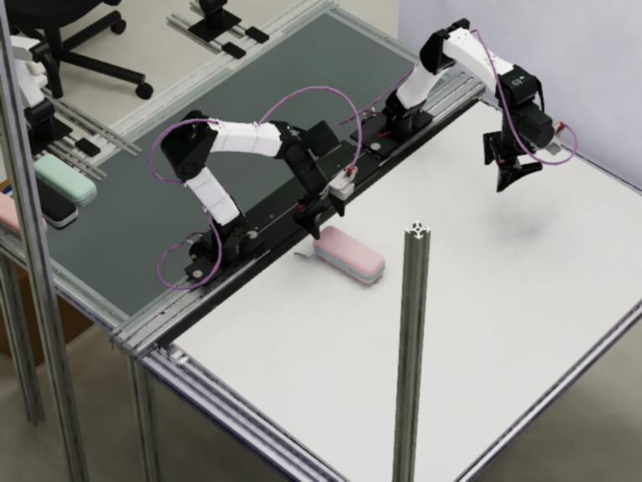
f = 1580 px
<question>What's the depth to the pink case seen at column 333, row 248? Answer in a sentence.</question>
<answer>In camera coordinates, the pink case seen at column 333, row 248 has a depth of 3.67m.</answer>
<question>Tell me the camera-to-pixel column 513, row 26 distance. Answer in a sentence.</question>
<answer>Pixel column 513, row 26 is at a depth of 3.97m.</answer>
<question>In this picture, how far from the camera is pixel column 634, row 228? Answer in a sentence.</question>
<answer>Pixel column 634, row 228 sits 3.79m from the camera.</answer>
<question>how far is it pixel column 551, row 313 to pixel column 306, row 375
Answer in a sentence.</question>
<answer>The estimated distance from pixel column 306, row 375 to pixel column 551, row 313 is 0.58m.</answer>
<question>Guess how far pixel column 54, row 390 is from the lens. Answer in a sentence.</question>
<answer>Relative to the camera, pixel column 54, row 390 sits at a depth of 3.89m.</answer>
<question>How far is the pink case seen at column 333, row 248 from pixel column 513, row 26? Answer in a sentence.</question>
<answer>As the crow flies, the pink case seen at column 333, row 248 to pixel column 513, row 26 is 0.78m.</answer>
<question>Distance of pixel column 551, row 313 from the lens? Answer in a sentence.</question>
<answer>The estimated depth of pixel column 551, row 313 from the camera is 3.60m.</answer>
